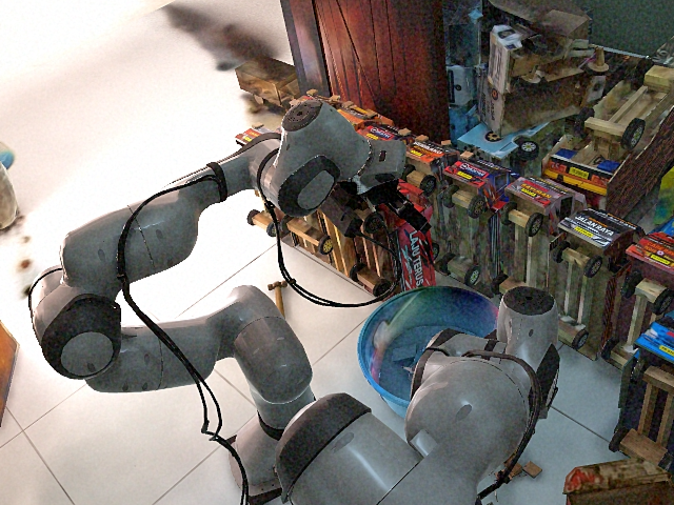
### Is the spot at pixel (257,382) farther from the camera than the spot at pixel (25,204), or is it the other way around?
spot at pixel (25,204)

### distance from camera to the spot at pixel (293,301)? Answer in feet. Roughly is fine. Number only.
6

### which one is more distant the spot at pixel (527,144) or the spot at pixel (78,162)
spot at pixel (78,162)

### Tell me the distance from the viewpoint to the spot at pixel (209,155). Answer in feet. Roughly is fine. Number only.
8

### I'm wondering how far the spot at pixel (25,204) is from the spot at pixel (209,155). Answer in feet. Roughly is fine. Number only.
2

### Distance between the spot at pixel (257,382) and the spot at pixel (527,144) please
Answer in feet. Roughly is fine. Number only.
3

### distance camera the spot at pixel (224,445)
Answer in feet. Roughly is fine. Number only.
4

